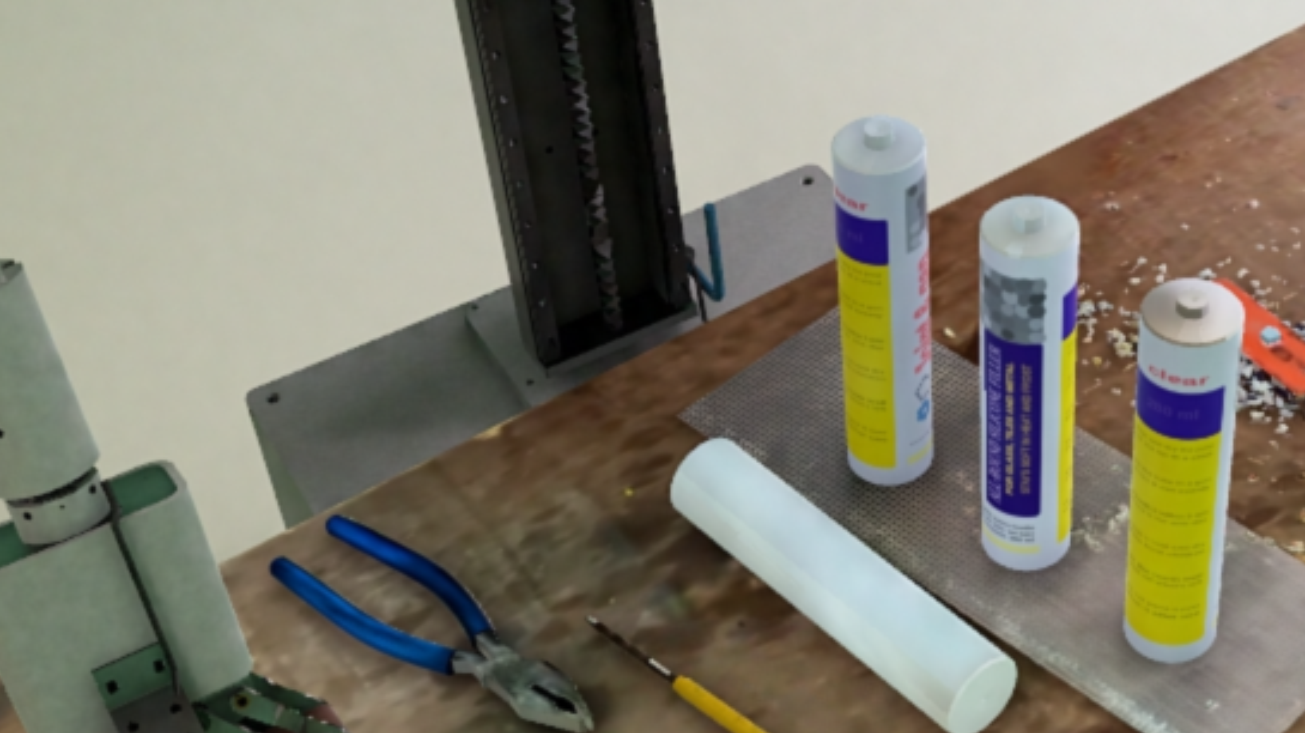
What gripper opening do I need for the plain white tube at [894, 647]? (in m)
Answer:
Looks like 0.046 meters.
